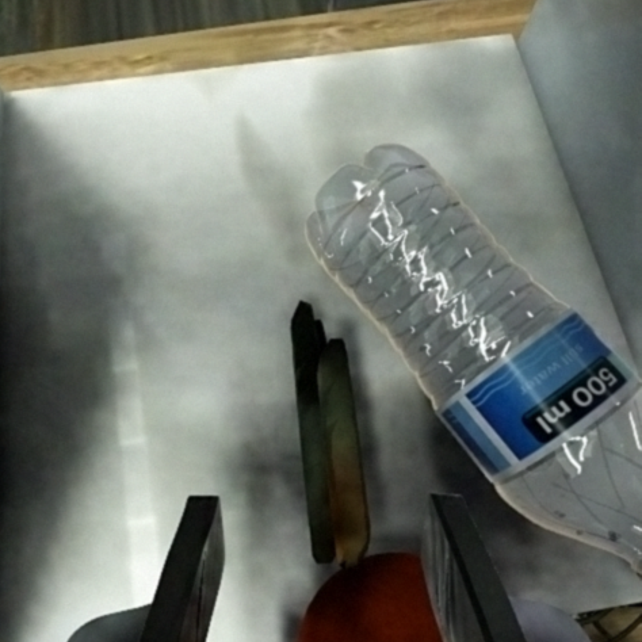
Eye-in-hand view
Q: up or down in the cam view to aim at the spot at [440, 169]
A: up
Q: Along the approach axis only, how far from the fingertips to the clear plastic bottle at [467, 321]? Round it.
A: roughly 8 centimeters
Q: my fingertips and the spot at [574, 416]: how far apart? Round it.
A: roughly 10 centimeters
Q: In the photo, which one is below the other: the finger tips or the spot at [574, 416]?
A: the finger tips
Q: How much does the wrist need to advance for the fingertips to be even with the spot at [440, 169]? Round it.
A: roughly 20 centimeters
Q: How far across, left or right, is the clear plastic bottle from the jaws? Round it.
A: right 6 centimeters
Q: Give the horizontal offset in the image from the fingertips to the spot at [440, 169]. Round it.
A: right 7 centimeters
